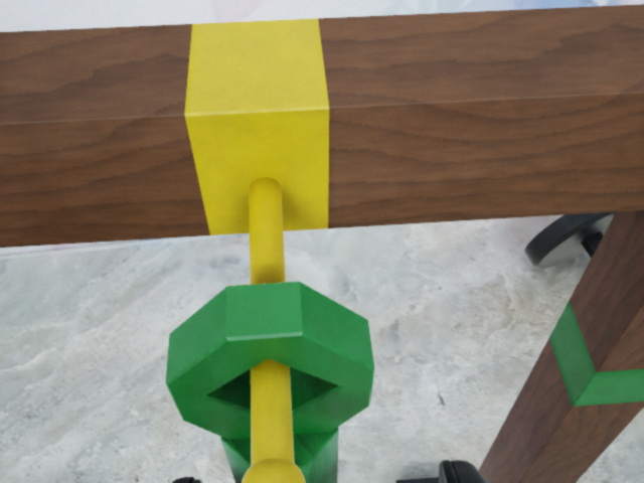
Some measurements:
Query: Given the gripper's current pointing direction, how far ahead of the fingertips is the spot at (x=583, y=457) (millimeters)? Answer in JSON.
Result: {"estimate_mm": 66}
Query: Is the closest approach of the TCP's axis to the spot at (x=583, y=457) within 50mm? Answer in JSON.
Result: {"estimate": false}
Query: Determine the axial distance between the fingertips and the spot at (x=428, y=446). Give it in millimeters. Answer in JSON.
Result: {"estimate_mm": 218}
